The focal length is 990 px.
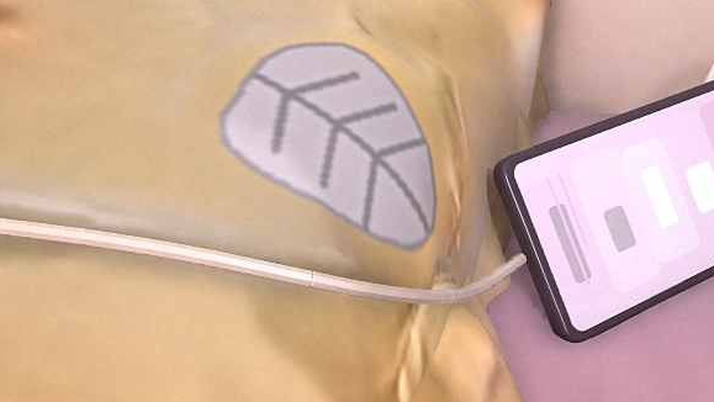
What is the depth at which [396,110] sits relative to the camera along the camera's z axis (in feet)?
1.155

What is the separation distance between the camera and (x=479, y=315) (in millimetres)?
357

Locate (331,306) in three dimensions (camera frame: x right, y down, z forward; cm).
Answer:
(-0.7, 3.0, 28.1)

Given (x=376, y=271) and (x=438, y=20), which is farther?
(x=438, y=20)

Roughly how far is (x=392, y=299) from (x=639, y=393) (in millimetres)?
116

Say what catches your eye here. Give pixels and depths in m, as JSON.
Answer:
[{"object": "smartphone", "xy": [699, 178], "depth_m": 0.416}]

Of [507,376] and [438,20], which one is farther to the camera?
[438,20]

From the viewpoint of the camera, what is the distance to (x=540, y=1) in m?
0.525

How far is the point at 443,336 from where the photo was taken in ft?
1.069

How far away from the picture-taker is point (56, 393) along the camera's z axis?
0.286 meters

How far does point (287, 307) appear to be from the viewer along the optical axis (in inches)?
10.98

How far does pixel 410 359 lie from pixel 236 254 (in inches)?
2.42

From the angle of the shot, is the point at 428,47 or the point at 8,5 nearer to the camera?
the point at 8,5

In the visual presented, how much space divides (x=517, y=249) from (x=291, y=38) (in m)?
0.140

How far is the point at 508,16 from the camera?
0.512 meters

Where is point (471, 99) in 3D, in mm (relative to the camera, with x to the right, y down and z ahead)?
(48, -42, 408)

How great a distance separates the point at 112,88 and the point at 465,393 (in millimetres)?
149

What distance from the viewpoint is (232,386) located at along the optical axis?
0.901 feet
